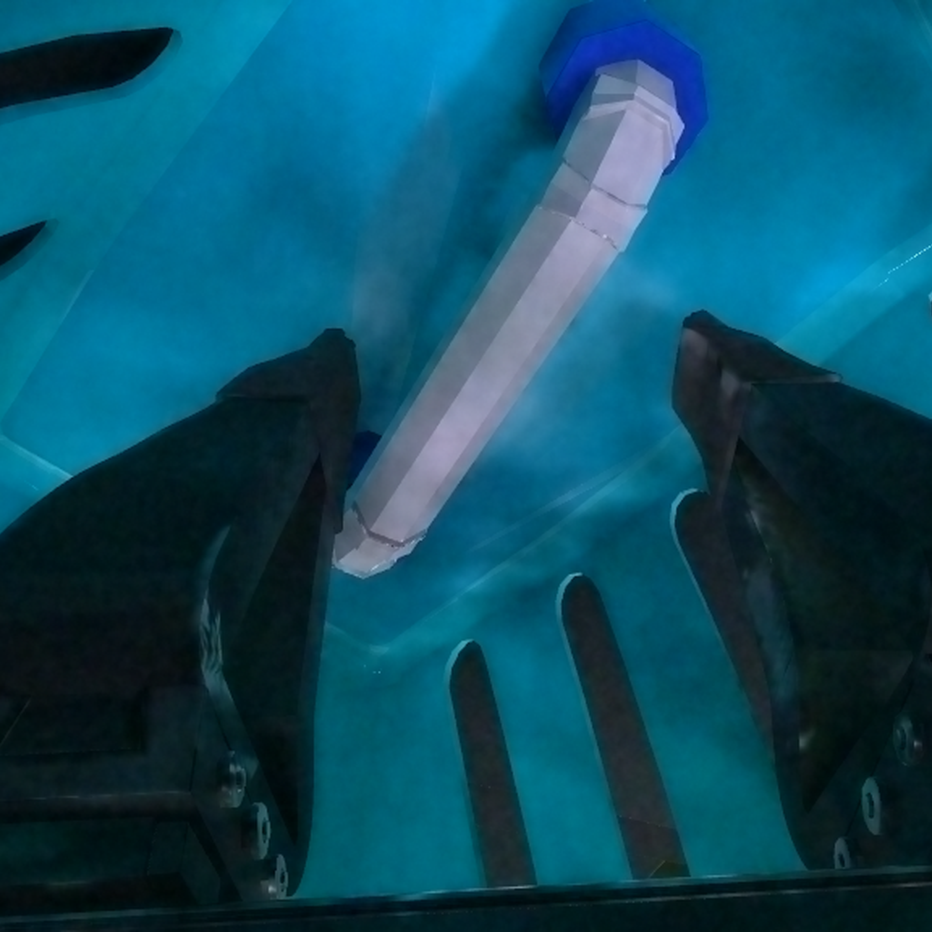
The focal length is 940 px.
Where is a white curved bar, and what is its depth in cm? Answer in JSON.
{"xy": [644, 84], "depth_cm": 12.6}
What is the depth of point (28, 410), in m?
0.175
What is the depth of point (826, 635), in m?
0.114
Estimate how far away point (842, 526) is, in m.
0.097
